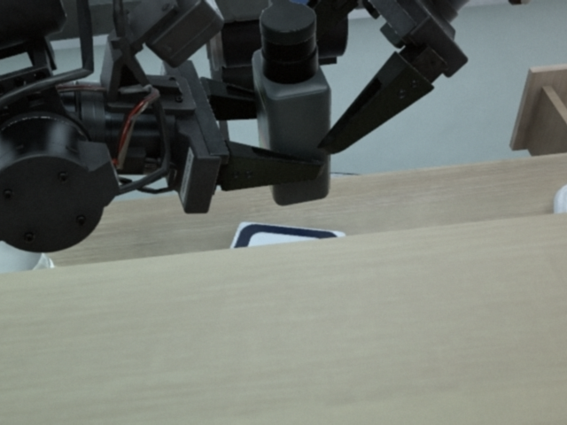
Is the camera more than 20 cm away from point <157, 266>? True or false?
true
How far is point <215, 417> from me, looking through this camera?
approximately 21.8 cm
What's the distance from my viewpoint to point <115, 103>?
approximately 39.0 cm
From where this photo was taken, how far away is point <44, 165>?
approximately 31.6 cm
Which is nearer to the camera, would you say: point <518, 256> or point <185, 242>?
point <518, 256>
